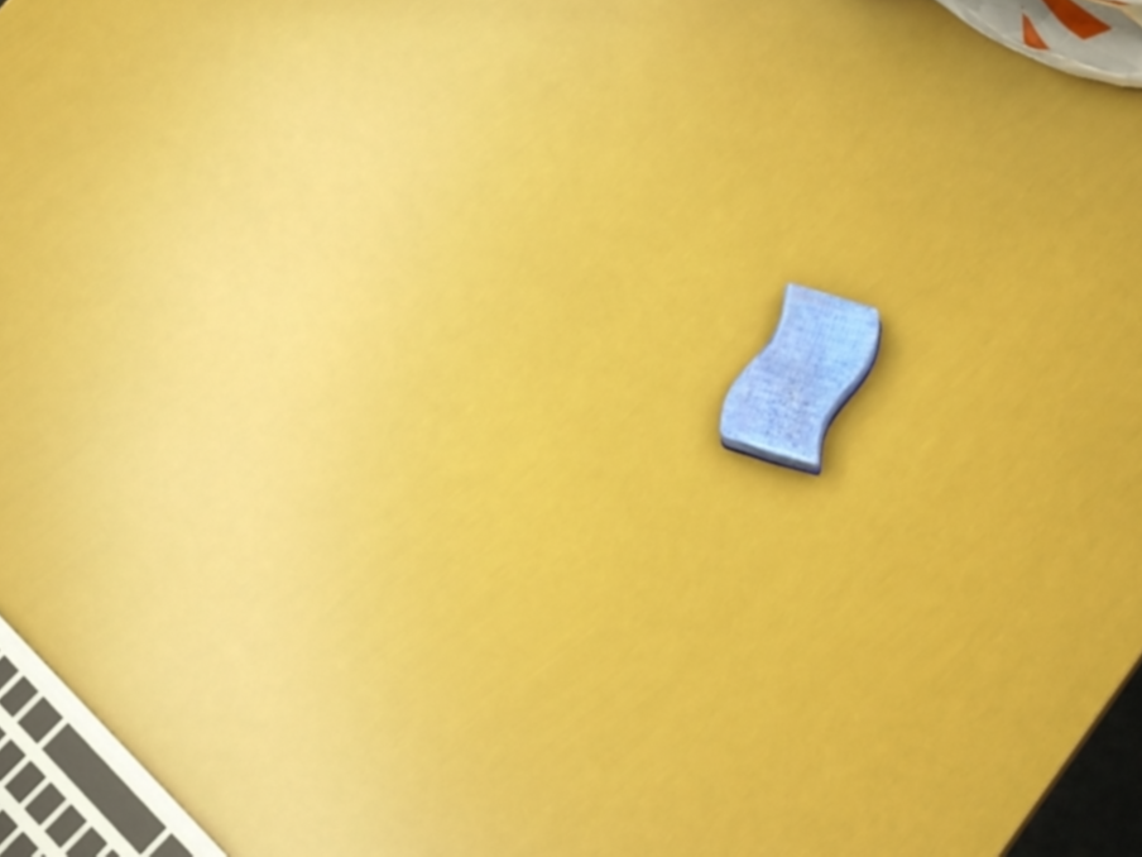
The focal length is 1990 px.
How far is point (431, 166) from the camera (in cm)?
134.8
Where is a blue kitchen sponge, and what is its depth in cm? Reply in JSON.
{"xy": [791, 381], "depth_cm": 121.2}
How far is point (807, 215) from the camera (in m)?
1.279
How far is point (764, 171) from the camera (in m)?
1.297
